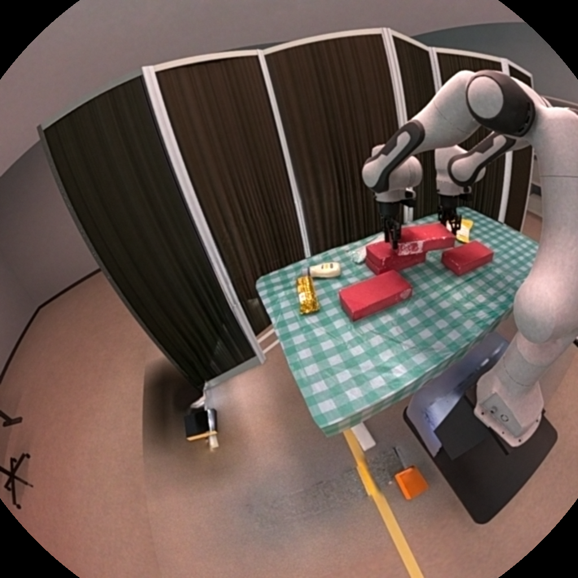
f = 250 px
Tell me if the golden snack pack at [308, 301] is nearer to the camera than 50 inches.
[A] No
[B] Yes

B

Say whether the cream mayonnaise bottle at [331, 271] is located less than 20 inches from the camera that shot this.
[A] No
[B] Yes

A

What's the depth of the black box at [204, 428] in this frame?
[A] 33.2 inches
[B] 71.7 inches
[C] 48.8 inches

C

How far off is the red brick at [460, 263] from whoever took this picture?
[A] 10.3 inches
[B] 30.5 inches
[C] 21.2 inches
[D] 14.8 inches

B

